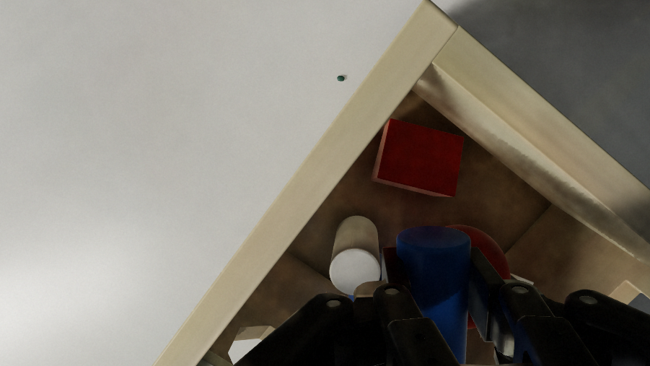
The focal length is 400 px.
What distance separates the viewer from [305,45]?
221 millimetres

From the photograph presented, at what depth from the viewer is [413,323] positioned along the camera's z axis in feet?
0.318

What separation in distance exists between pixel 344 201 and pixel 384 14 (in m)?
0.105

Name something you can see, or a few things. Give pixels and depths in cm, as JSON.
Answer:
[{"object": "red block", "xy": [430, 170], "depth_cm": 18.9}]

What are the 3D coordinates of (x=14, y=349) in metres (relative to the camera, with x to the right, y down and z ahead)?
(-0.211, 0.114, 0.292)

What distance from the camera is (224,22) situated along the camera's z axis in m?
0.222

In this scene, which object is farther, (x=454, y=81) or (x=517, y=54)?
(x=517, y=54)

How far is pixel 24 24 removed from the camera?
235 mm

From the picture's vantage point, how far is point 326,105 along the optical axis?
0.746 feet

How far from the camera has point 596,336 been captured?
0.106m

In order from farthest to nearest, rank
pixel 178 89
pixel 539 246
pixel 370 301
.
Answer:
pixel 178 89 > pixel 539 246 > pixel 370 301

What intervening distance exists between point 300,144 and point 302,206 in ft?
0.475

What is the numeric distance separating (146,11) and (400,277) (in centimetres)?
19.5

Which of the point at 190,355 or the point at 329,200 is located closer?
the point at 190,355

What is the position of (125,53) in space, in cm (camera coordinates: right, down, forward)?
(-10.8, -7.1, 23.2)

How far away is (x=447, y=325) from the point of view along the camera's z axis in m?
0.146

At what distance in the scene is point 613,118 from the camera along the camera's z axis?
211 millimetres

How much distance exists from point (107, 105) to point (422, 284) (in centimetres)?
20.4
